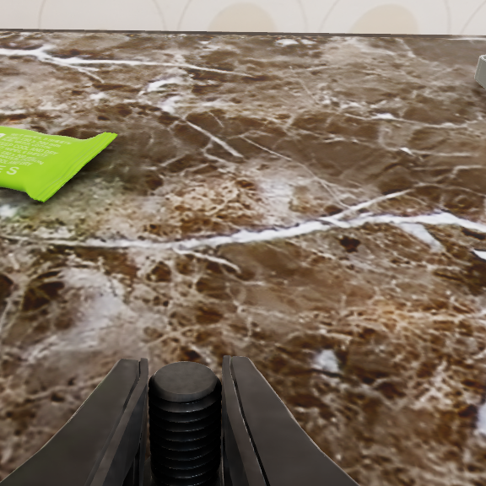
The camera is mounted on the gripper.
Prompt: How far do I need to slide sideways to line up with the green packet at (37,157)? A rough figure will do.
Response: Something like 7 centimetres left.

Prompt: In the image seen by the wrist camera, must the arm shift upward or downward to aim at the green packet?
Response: Shift up.

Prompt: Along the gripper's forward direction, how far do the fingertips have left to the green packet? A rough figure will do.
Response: Approximately 13 centimetres.

